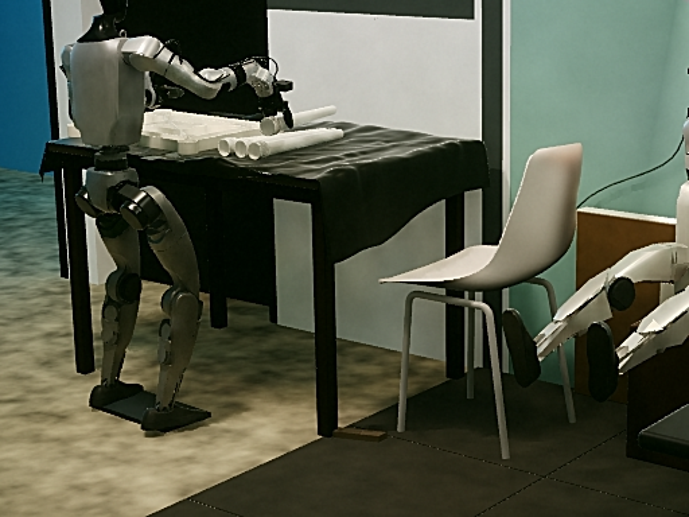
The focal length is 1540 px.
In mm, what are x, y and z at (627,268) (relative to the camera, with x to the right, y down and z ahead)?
(738, 26, 3998)

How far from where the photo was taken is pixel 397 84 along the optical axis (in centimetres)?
482.2

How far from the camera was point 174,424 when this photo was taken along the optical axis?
14.241 ft

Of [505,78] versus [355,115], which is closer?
[505,78]

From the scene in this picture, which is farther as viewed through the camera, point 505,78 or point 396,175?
point 505,78

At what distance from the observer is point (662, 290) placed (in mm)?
4303

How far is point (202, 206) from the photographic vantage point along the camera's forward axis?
5.692 m

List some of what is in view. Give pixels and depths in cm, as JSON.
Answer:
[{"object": "white table leg", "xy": [275, 147], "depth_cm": 436.9}, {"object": "black table cover", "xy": [364, 203], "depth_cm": 415.1}]

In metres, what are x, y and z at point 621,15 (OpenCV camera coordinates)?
(0.770, -0.677, 4.278)

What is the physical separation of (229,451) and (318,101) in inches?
53.69

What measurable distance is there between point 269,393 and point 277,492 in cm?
79.5

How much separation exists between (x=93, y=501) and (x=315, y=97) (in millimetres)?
1721

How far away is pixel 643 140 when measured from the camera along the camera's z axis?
14.145 ft

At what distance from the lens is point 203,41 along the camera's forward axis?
18.095ft

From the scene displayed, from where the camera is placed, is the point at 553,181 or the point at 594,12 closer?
the point at 553,181

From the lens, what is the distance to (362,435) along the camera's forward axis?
166.08 inches

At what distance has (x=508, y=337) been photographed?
3869mm

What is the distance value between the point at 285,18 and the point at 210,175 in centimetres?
99.1
